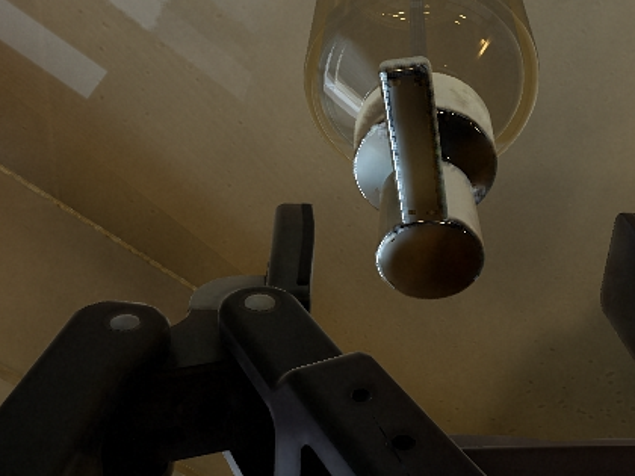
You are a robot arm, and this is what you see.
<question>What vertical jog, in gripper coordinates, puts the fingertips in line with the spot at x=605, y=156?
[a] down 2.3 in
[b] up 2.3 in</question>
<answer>[a]</answer>
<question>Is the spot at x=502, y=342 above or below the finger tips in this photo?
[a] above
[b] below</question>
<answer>[b]</answer>
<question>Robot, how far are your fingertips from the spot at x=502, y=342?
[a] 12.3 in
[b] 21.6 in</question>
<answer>[a]</answer>
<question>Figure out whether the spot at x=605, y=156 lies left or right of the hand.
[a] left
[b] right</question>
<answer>[b]</answer>
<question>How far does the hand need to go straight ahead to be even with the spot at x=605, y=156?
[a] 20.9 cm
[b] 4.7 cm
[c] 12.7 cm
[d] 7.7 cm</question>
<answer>[a]</answer>
